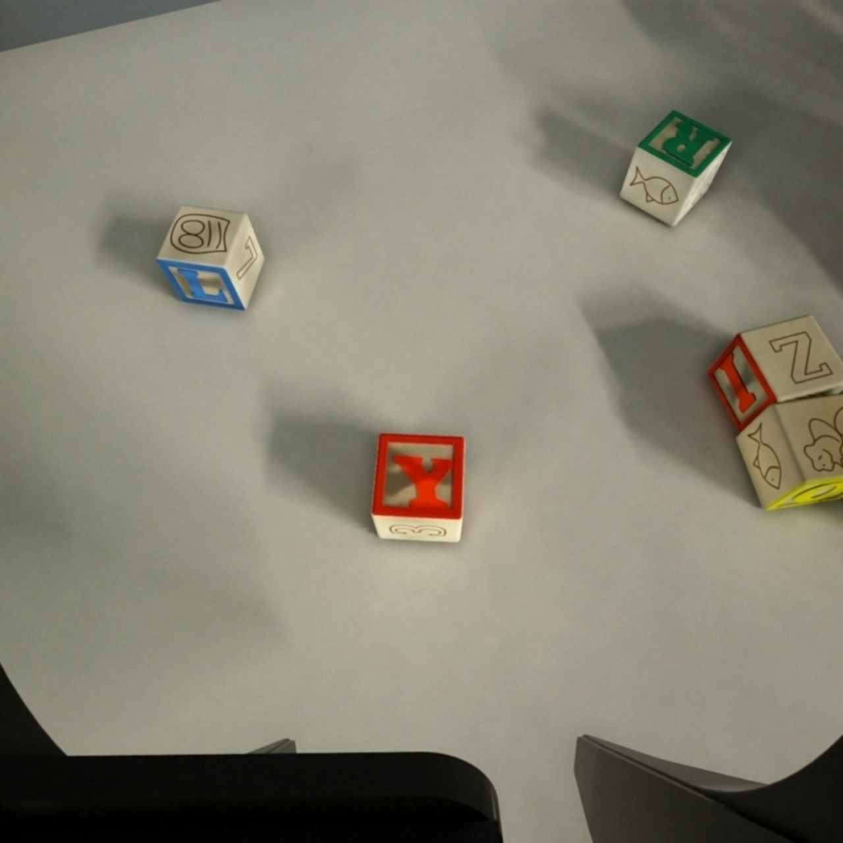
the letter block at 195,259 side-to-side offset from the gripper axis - 94 mm left
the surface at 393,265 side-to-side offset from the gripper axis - 16 mm left
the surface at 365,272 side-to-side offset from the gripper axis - 29 mm left
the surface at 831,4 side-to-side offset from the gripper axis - 231 mm right
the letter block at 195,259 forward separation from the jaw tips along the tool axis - 149 mm
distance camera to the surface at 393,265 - 286 mm
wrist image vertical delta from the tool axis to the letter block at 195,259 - 95 mm up
